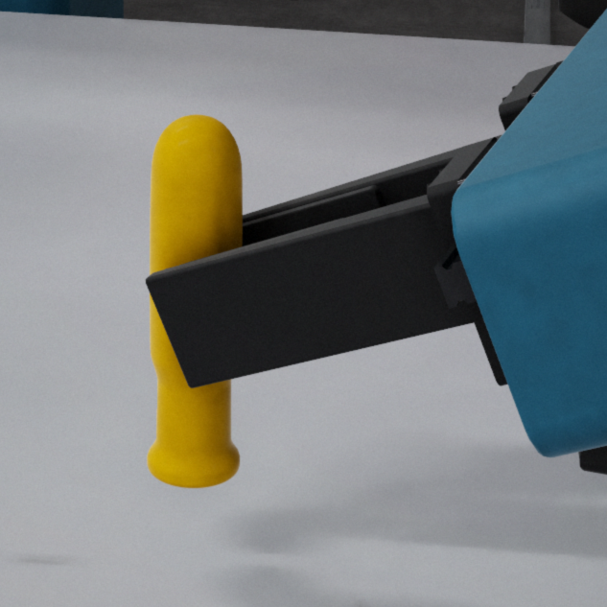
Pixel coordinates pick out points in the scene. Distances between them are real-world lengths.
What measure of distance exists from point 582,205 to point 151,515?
17.8cm

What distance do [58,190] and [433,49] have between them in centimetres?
20.6

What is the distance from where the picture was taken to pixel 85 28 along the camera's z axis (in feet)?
2.692

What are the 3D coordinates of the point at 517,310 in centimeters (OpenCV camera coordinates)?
(3.3, 0.1, 33.4)

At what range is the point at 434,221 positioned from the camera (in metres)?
0.390

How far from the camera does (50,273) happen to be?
1.963 ft

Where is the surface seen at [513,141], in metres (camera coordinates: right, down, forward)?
(0.034, -0.027, 0.356)

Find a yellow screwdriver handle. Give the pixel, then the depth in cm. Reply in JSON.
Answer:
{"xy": [178, 232], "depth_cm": 42.0}

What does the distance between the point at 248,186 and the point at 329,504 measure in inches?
8.04

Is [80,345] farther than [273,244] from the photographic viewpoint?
Yes

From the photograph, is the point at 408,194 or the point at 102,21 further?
the point at 102,21

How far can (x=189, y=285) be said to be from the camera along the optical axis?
415 mm

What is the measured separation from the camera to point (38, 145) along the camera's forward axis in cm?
69.6

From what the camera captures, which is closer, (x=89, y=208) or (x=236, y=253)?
(x=236, y=253)

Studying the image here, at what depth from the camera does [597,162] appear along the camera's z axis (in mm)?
326

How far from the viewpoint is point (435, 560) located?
46.1cm

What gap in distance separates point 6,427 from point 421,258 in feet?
0.504

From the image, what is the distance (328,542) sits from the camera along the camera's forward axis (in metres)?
0.467
